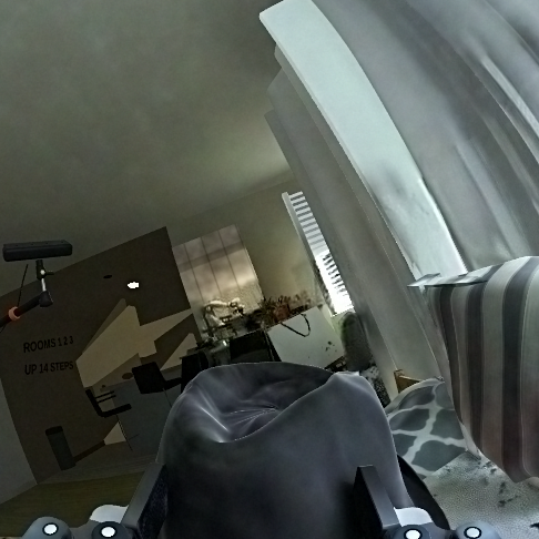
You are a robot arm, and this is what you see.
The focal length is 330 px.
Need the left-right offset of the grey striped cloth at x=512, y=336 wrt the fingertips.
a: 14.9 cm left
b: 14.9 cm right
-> b
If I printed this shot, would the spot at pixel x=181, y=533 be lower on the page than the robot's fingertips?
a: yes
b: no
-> a
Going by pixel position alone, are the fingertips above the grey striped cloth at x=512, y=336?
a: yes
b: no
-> b
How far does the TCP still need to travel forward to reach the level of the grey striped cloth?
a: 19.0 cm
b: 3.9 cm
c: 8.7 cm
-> b
